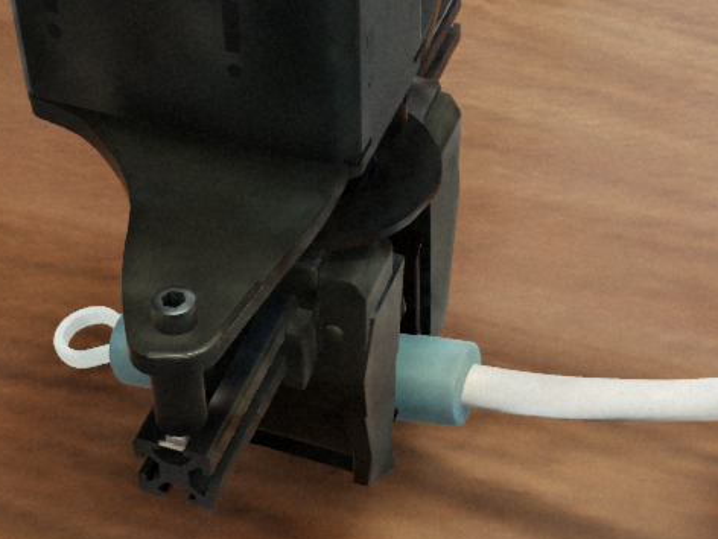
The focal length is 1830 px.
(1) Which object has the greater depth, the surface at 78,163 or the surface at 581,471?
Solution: the surface at 78,163
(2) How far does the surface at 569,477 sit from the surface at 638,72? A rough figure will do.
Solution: 4 in
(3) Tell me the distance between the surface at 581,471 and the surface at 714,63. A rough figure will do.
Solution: 4 in
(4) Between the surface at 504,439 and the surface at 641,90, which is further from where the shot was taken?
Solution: the surface at 641,90
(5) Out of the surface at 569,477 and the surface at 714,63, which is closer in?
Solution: the surface at 569,477
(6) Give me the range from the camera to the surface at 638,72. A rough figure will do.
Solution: 14 in
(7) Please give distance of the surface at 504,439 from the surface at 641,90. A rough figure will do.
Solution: 4 in
